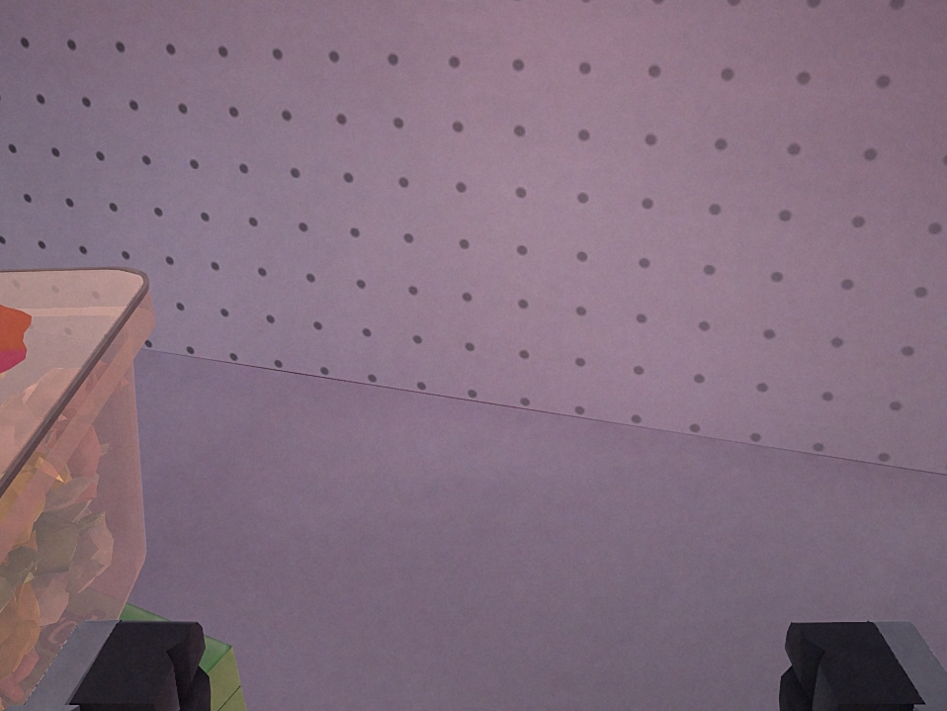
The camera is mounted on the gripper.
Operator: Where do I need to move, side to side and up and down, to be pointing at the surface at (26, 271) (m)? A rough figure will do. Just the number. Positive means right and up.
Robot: [-0.09, 0.04]
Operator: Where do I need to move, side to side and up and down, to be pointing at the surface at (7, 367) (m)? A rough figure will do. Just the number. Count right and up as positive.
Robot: [-0.07, 0.03]
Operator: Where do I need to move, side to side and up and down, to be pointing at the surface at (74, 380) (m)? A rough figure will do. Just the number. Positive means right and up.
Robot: [-0.06, 0.03]
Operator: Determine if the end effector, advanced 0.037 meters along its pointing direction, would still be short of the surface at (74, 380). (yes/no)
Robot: No
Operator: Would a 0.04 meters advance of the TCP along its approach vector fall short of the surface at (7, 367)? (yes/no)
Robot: No
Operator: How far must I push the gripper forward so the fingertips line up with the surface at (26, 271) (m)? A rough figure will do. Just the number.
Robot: 0.06
